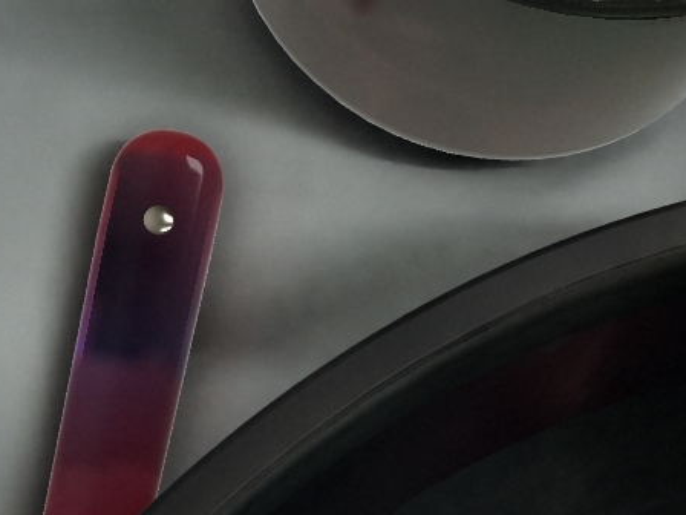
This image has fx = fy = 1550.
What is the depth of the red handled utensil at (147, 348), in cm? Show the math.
True span ≈ 1.6 cm
Opposite edges: (78, 335), (188, 357)
Span in pixels = √((188 - 78)² + (357 - 335)²) = 112 px
Depth = focal length · true span / span in pixels = 1550 · 1.6 / 112 = 22.1 cm
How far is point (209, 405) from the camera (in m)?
0.236
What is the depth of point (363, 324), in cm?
24.4
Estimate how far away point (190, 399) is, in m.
0.236
